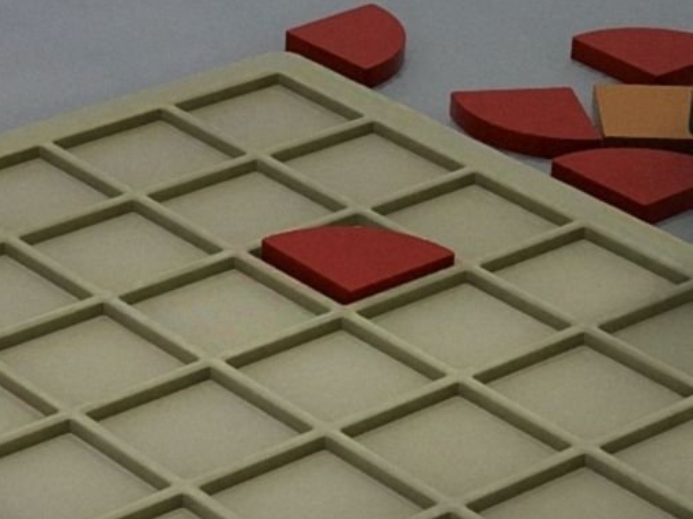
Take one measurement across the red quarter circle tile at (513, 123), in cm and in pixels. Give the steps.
Actual size ≈ 2.6 cm
Edge pixels: (460, 126), (591, 121)
Size in pixels = sqrt((591 - 460)^2 + (126 - 121)^2) = 131 px
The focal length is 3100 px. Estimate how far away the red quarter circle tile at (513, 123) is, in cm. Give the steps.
Distance = focal length * actual size / size in pixels = 3100 * 2.6 / 131 = 61.5 cm
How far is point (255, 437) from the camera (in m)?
0.49
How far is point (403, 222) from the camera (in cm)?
56.0
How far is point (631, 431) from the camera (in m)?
0.49
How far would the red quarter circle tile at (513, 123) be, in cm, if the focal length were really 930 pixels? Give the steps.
Distance = focal length * actual size / size in pixels = 930 * 2.6 / 131 = 18.5 cm
